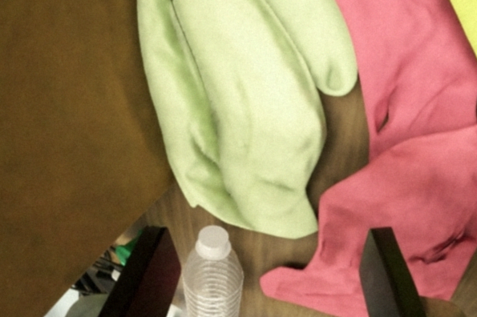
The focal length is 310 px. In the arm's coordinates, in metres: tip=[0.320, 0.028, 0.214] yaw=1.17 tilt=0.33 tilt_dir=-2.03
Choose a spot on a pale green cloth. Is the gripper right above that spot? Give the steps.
Pale green cloth: pixel (255, 22)
Going straight down, the gripper lands at: (337, 108)
Gap right in the picture ≈ -0.044 m
Gap up in the picture ≈ 0.056 m
Picture right, in the arm's axes = (cos(yaw), sin(yaw)) = (cos(1.17), sin(1.17)) = (0.390, 0.921)
Picture up, in the arm's axes = (-sin(yaw), cos(yaw)) = (-0.921, 0.390)
Move = gap right × picture right + gap up × picture up = -0.044 × (0.390, 0.921) + 0.056 × (-0.921, 0.390) = (-0.069, -0.019) m
Goal = tip + move = (0.320, 0.028) + (-0.069, -0.019) = (0.251, 0.009) m
Distance to move = √((-0.069)² + (-0.019)²) = 0.072 m
Lined up (within 0.02 m)? 0.072 ≥ 0.02, so no
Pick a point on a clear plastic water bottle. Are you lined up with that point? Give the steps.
Clear plastic water bottle: pixel (208, 270)
Going straight down, the gripper lands at: (337, 108)
Gap right in the picture ≈ -0.091 m
Gap up in the picture ≈ -0.139 m
Picture right, in the arm's axes = (cos(yaw), sin(yaw)) = (cos(1.17), sin(1.17)) = (0.390, 0.921)
Picture up, in the arm's axes = (-sin(yaw), cos(yaw)) = (-0.921, 0.390)
Move = gap right × picture right + gap up × picture up = -0.091 × (0.390, 0.921) + (-0.139) × (-0.921, 0.390) = (0.093, -0.138) m
Goal = tip + move = (0.320, 0.028) + (0.093, -0.138) = (0.413, -0.110) m
Distance to move = √(0.093² + (-0.138)²) = 0.166 m
Lined up (within 0.02 m)? 0.166 ≥ 0.02, so no
